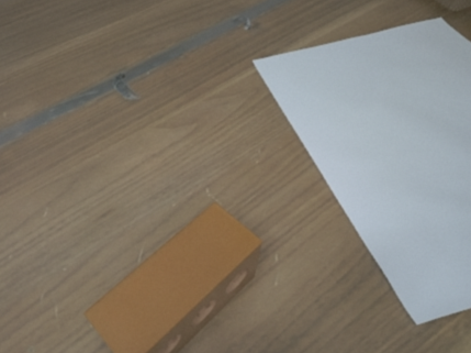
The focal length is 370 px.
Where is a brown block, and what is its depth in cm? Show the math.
Pixel: (205, 280)
Edges: (112, 351), (242, 224)
Size in the image = √((242 - 112)² + (351 - 224)²) = 182 px
Real size ≈ 9.8 cm
Distance = focal length × real size / size in the image = 370 × 9.8 / 182 = 19.9 cm
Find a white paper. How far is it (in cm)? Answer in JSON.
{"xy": [400, 164], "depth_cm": 29.5}
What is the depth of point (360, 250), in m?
0.258
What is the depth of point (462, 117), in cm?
31.8
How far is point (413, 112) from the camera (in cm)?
32.3
